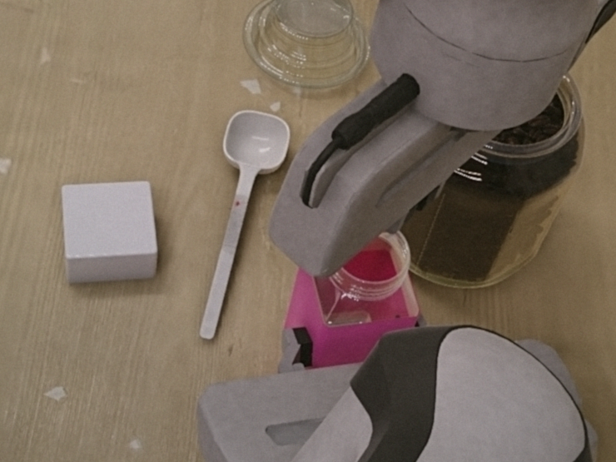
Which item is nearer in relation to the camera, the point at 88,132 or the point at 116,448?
the point at 116,448

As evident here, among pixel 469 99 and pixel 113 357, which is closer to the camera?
pixel 469 99

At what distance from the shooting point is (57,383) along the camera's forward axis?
28.68 inches

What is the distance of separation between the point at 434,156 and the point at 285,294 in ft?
0.820

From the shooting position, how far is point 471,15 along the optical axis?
1.551 feet

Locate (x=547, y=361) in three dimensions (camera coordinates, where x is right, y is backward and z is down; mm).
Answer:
(130, -664, 71)

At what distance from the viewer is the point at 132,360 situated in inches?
29.27

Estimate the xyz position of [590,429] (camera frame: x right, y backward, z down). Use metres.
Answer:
(0.140, -0.608, 0.098)

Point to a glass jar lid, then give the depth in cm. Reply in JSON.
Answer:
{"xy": [305, 42], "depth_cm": 85.5}

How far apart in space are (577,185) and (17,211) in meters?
0.389

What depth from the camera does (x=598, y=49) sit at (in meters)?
0.951

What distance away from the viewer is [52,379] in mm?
730

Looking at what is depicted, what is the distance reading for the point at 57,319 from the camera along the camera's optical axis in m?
0.752

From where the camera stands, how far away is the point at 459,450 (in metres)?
0.402

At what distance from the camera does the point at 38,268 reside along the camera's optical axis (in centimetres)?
77.1

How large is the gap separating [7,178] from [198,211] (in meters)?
0.127

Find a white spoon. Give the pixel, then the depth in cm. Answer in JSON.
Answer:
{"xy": [267, 142], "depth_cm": 84.6}

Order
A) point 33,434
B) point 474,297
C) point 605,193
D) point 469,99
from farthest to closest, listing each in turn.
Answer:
point 605,193
point 474,297
point 33,434
point 469,99

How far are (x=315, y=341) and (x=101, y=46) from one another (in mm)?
319
